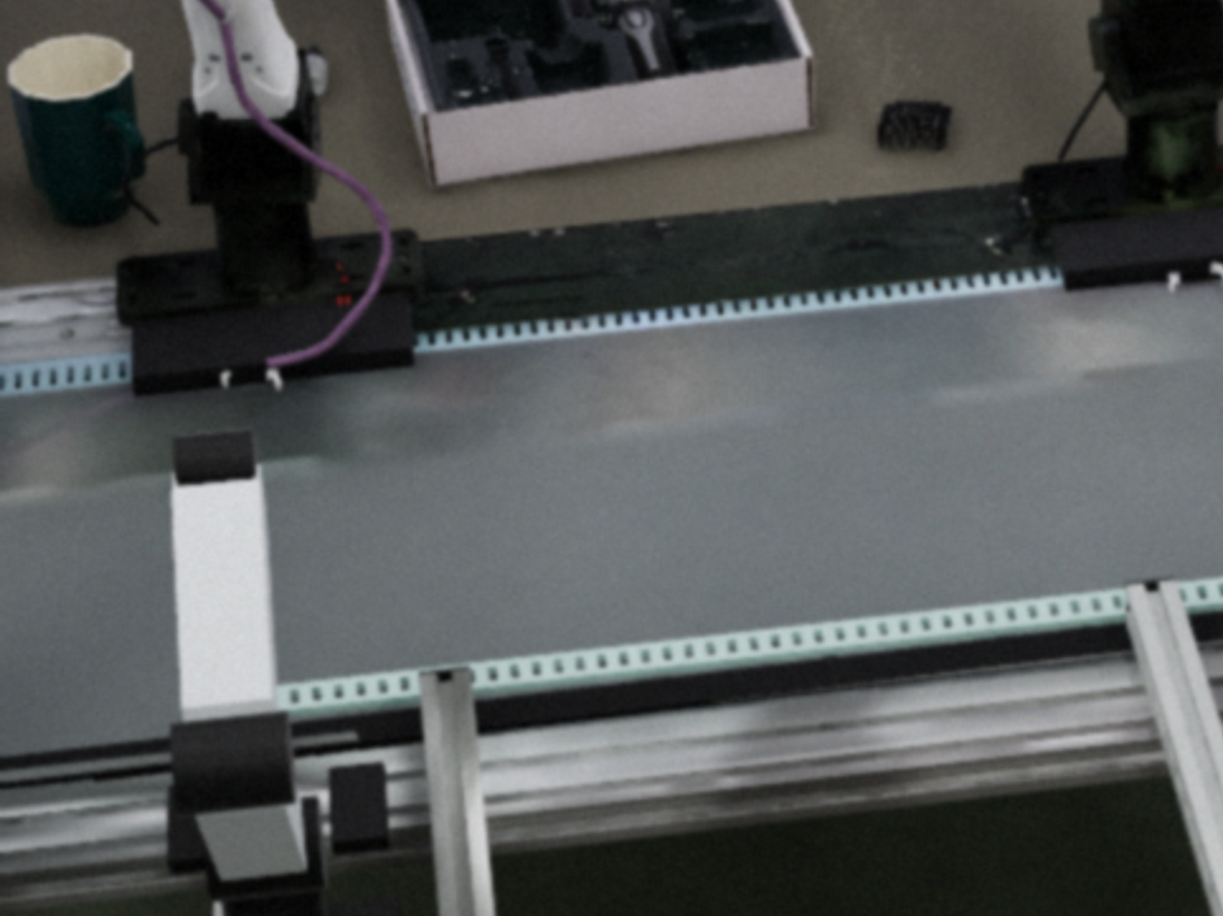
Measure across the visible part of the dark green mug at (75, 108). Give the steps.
Actual span ≈ 13.1 cm
Endpoints: (65, 38), (93, 228)
Apparent span = √((93 − 65)² + (228 − 38)²) = 192 px
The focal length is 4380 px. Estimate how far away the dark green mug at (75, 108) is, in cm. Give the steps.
Depth = focal length × actual span / apparent span = 4380 × 13.1 / 192 = 298.8 cm
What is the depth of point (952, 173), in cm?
302.6
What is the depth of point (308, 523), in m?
2.70
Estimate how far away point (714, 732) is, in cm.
251.5
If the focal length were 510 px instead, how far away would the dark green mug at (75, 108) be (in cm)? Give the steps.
Depth = focal length × actual span / apparent span = 510 × 13.1 / 192 = 34.8 cm
